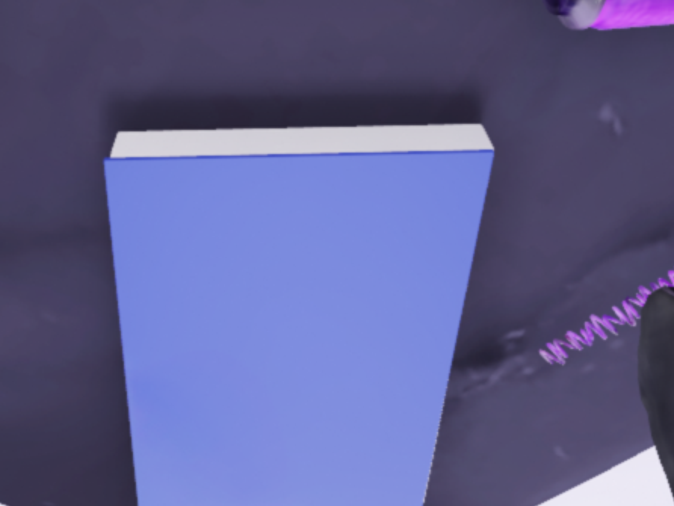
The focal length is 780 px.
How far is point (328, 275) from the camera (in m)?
0.136
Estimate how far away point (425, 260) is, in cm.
13.4
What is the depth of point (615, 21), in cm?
10.3
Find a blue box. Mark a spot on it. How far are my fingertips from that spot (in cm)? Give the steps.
Where the fingertips would meet: pixel (293, 327), depth ≈ 10.5 cm
Blue box: pixel (253, 336), depth ≈ 14.3 cm
Ahead = object depth - fingertip depth = 14.3 - 10.5 = 3.8 cm
Right of the fingertips ≈ -0.6 cm
Down from the fingertips ≈ 1.0 cm
Total distance = √(ahead² + right² + down²) = √(3.8² + (-0.6)² + 1.0²) = 4.0 cm
